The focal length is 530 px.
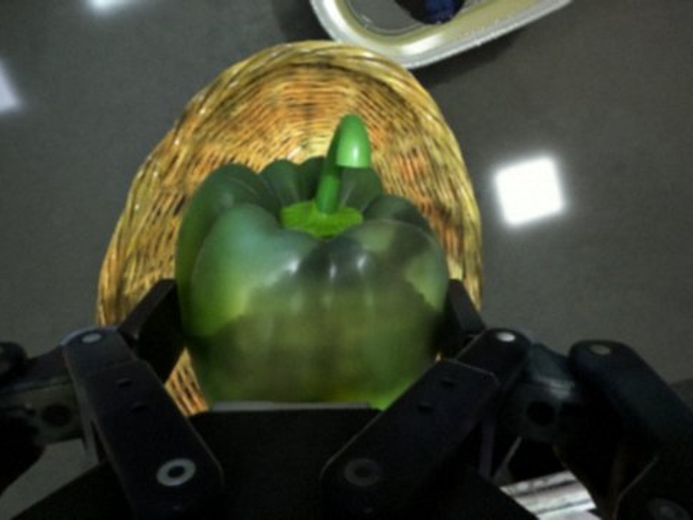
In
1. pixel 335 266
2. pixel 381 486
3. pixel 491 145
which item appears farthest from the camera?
pixel 491 145

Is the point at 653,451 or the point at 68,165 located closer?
the point at 653,451

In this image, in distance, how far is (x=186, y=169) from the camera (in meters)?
0.237

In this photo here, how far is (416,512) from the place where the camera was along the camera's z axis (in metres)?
0.074

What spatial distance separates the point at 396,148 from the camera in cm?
24.5

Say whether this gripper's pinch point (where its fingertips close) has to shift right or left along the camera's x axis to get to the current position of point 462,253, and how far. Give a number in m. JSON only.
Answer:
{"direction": "right", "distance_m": 0.064}

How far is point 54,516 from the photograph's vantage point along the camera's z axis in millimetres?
73

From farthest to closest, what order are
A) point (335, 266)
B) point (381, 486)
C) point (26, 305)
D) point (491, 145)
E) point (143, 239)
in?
point (26, 305), point (491, 145), point (143, 239), point (335, 266), point (381, 486)

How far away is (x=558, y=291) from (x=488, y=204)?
68mm

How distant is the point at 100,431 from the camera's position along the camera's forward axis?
8.4cm

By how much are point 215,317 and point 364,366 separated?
0.039m

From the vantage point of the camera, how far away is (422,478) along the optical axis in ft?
0.243

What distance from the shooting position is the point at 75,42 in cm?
26.3

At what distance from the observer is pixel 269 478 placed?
7.9 centimetres

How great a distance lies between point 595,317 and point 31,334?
0.336 m

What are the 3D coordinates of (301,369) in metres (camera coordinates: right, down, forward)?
(-0.011, 0.027, 0.130)

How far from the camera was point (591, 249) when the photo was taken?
0.974 ft

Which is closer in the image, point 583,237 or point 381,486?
point 381,486

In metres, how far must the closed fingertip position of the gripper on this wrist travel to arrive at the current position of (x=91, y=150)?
0.179

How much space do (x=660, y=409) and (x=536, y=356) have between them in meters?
0.031

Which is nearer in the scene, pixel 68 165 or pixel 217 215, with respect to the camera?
pixel 217 215

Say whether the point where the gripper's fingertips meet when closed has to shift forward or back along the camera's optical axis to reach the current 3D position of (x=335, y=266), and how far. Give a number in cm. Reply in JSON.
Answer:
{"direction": "back", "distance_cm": 4.8}

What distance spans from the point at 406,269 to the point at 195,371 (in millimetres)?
65

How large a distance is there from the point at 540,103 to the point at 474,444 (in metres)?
0.222

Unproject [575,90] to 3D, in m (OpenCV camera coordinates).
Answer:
(0.116, -0.086, 0.269)

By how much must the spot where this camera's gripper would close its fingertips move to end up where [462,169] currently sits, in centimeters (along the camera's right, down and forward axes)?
(5.9, -4.9, 4.5)

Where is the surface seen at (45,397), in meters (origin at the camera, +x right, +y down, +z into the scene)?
(-0.063, 0.029, 0.111)
